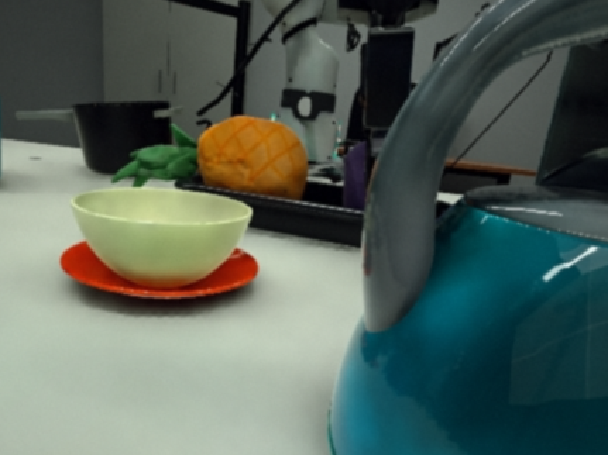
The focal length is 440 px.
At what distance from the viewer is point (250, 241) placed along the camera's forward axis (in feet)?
1.072

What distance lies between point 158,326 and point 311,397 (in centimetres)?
7.4

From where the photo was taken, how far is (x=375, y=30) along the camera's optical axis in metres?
0.281

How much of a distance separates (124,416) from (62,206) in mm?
294

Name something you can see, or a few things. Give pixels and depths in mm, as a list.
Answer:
- orange pineapple (270,172): 358 mm
- pale green bowl (154,240): 174 mm

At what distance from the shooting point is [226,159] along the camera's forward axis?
363mm

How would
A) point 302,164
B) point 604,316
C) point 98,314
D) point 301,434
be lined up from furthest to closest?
point 302,164
point 98,314
point 301,434
point 604,316

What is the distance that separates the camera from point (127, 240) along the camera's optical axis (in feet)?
0.570

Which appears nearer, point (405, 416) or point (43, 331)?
point (405, 416)

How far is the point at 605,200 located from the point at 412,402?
6.3cm

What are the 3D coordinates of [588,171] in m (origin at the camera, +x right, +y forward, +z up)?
(0.080, 0.129, 0.015)

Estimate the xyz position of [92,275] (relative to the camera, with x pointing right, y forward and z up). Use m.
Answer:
(-0.100, 0.203, -0.023)

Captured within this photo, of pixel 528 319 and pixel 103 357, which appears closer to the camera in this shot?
pixel 528 319

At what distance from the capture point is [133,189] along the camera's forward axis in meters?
0.238

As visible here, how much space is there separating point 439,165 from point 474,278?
0.026 m

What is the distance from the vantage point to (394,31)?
0.279 meters

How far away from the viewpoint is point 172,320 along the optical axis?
18.6 centimetres

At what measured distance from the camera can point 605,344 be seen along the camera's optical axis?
7.3cm
